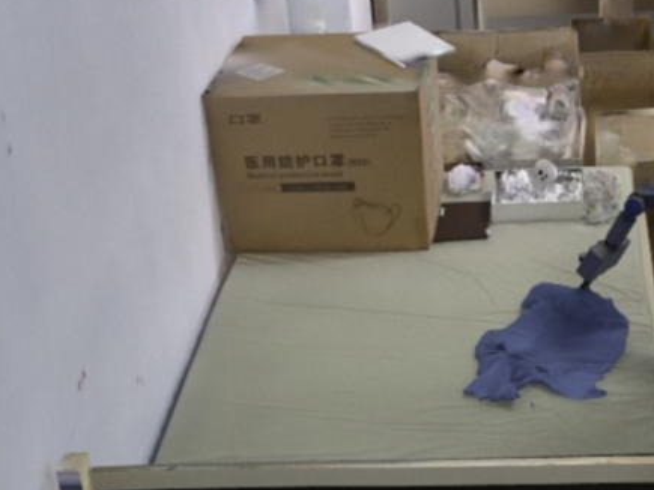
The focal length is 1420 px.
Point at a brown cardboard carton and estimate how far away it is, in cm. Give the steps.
Location: (314, 133)
Opposite edges: (210, 146), (441, 140)
Size in pixels = sqrt((441 - 210)^2 + (146 - 140)^2) = 231 px
Real size ≈ 70.9 cm
Distance = focal length * real size / size in pixels = 1420 * 70.9 / 231 = 435.8 cm
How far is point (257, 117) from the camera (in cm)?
399.5
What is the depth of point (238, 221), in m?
4.150
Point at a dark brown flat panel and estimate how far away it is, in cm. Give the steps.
Location: (447, 230)
Opposite edges: (437, 222), (490, 220)
Size in pixels = sqrt((490 - 437)^2 + (222 - 220)^2) = 53 px
Real size ≈ 15.9 cm
Distance = focal length * real size / size in pixels = 1420 * 15.9 / 53 = 426.0 cm
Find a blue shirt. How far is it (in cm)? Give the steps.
Location: (545, 344)
Opposite edges: (480, 338), (623, 352)
Size in pixels = sqrt((623 - 480)^2 + (352 - 338)^2) = 144 px
Real size ≈ 36.9 cm
Distance = focal length * real size / size in pixels = 1420 * 36.9 / 144 = 363.9 cm
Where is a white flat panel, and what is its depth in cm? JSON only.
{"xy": [403, 45], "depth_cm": 422.5}
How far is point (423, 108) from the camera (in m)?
4.019
